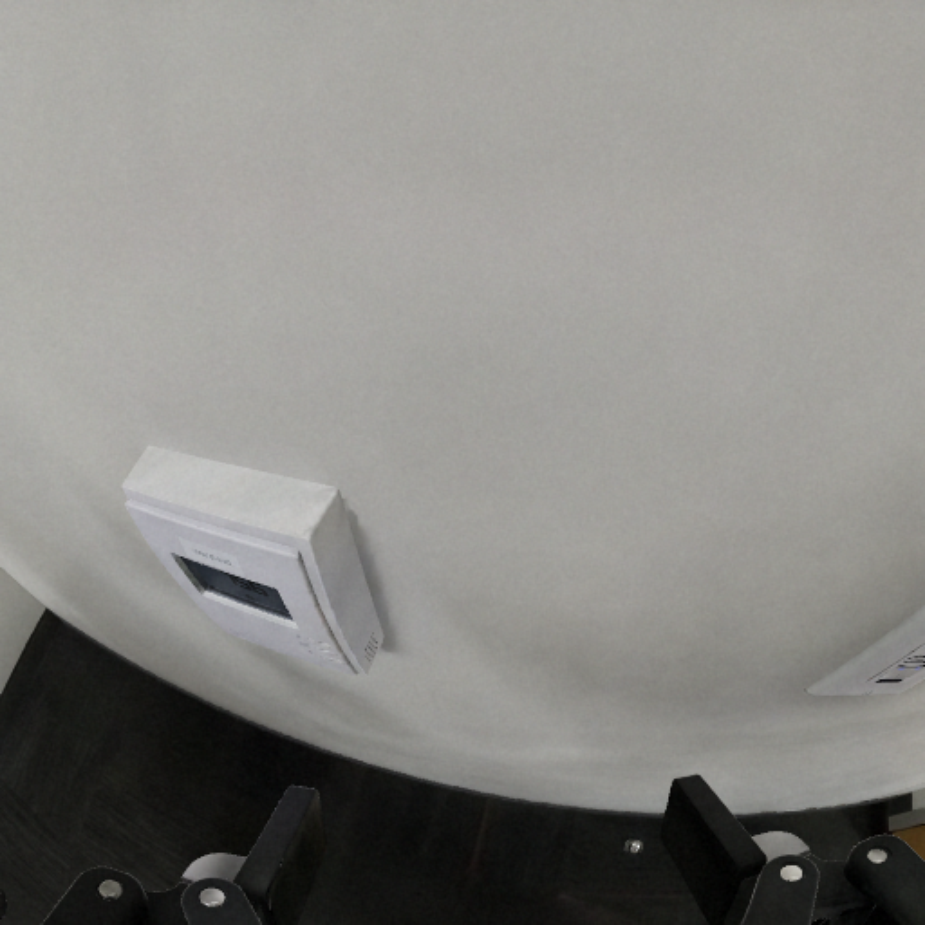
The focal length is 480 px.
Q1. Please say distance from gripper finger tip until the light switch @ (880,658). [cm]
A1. 17.4 cm

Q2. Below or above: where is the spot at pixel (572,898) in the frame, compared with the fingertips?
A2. below

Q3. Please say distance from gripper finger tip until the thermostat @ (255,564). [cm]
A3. 9.9 cm

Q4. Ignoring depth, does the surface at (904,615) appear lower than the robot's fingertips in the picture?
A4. no

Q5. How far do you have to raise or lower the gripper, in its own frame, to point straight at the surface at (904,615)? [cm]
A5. 3.0 cm up

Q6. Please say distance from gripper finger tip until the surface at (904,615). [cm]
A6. 16.5 cm

